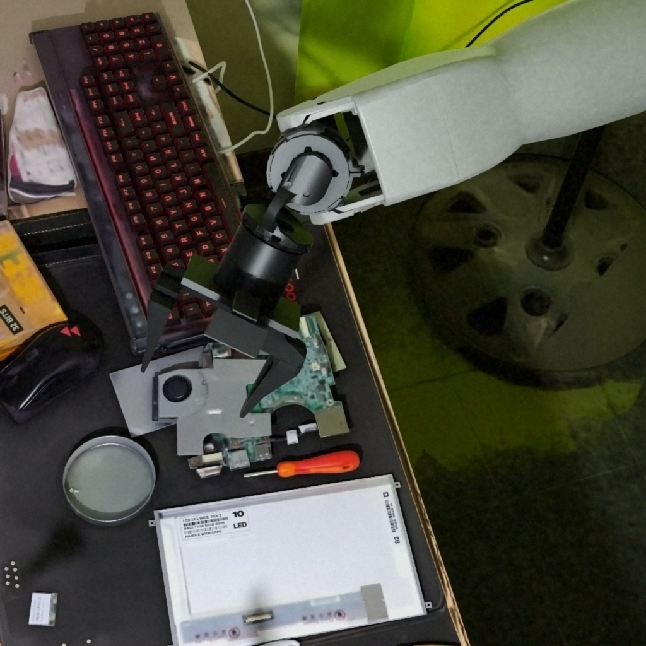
Query: Camera-to-white laptop screen panel located at (282,576) range?
A: 2.1ft B: 1.2ft C: 3.8ft
Result: C
Query: Estimate the camera's range to the red-orange screwdriver located at (335,462).
A: 3.9ft B: 0.9ft C: 1.9ft D: 8.0ft
Result: A
Query: Need depth of the small wireless card located at (42,602) from the camera.
A: 2.5ft B: 3.7ft
Result: B
Query: Does the spot at pixel (557,429) or the shallow round container located at (116,465) sit farther from the camera?
A: the spot at pixel (557,429) B: the shallow round container located at (116,465)
Result: A
Query: What is the Euclidean distance between the black computer mouse located at (43,384) and the red-orange screwdriver located at (335,462)?
A: 1.0ft B: 0.1ft C: 0.5ft D: 0.3ft
Result: A
Query: Nearer to camera: the black computer mouse located at (43,384), or the spot at pixel (258,37)?
A: the spot at pixel (258,37) B: the black computer mouse located at (43,384)
Result: B
Query: Estimate how far from the lens the spot at pixel (388,416) is.
A: 8.7ft B: 18.6ft C: 4.1ft
Result: C
